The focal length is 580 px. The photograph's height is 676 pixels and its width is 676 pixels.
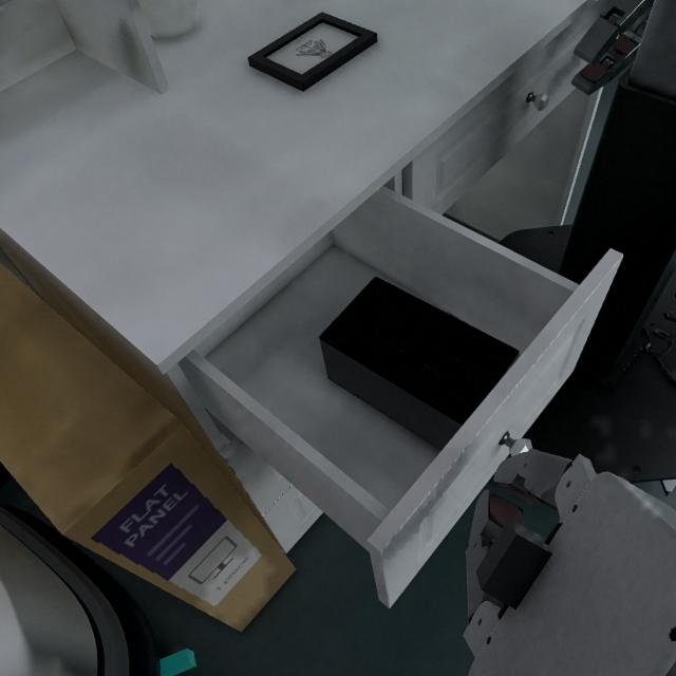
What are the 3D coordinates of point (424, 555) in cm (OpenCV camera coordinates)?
(9.4, 23.6, 63.4)

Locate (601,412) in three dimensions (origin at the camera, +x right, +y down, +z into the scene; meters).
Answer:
(0.454, 0.128, 1.005)

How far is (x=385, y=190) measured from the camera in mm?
757

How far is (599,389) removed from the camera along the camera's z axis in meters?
1.031

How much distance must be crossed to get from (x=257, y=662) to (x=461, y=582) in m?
0.409

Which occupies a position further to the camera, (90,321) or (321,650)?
(321,650)

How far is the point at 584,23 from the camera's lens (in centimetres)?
92.0

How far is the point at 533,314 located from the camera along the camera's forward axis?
2.317ft

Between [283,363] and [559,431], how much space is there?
50.3cm

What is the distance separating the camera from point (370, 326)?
2.333 ft

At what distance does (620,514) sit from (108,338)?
664 millimetres

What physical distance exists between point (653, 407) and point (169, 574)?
820mm

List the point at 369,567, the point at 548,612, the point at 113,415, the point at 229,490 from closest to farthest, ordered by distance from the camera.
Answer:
the point at 548,612, the point at 113,415, the point at 229,490, the point at 369,567

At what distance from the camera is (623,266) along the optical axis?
2.764 ft

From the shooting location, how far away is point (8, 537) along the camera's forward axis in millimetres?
931

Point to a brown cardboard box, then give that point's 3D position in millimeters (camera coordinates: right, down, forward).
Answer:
[120, 475], at (-217, 138, 584)

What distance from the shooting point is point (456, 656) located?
1050mm

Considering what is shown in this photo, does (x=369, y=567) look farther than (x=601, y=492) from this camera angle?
Yes
